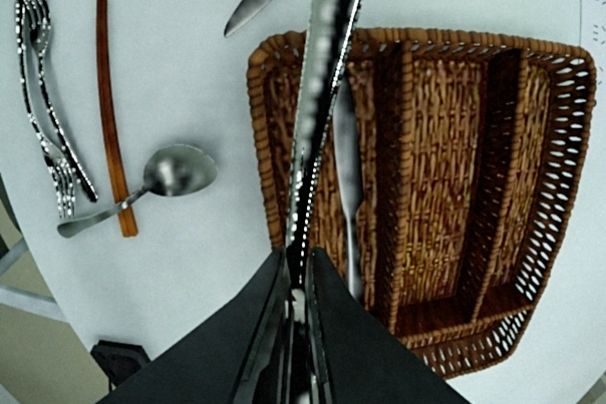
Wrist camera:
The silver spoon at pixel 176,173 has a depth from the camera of nine inches.
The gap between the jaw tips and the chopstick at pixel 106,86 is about eight inches.
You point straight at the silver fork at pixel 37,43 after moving eight inches left and three inches up.
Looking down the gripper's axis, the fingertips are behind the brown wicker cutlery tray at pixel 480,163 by five inches.
